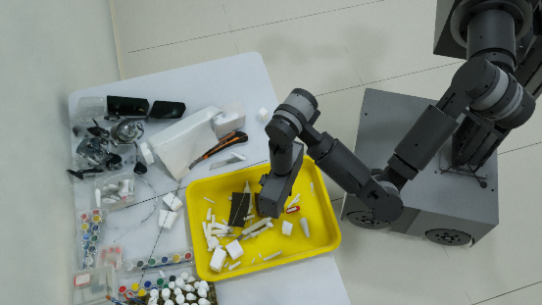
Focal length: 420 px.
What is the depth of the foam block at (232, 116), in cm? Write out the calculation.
Real size: about 9.4 cm
Opposite edges: (213, 123), (244, 112)
Apparent size = sqrt((244 - 213)^2 + (123 - 112)^2) = 33 px
Depth = focal length * real size / apparent size = 420 * 9.4 / 33 = 119.6 cm
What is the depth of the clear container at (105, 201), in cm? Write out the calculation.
Real size: about 8.5 cm
Opposite edges: (113, 177), (118, 208)
Apparent size = sqrt((118 - 113)^2 + (208 - 177)^2) = 31 px
Depth = focal length * real size / apparent size = 420 * 8.5 / 31 = 115.2 cm
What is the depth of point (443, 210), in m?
1.58
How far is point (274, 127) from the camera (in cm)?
74.4
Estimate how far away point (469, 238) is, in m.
1.72
